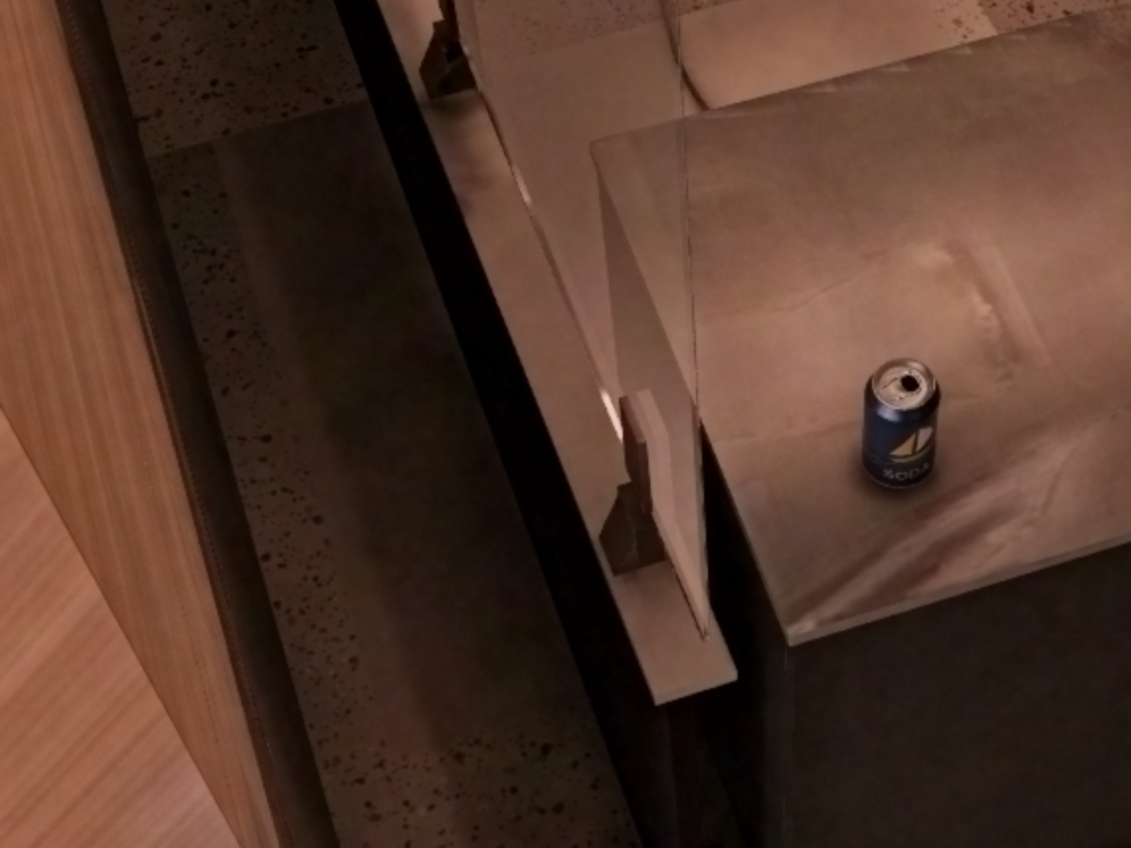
[request] At what distance from the camera does the soda can at [888, 398] appear?
[reply] 1.78 metres.
[request] Ignore everything else; how wide is the soda can at [888, 398]?
[reply] 0.06 metres.
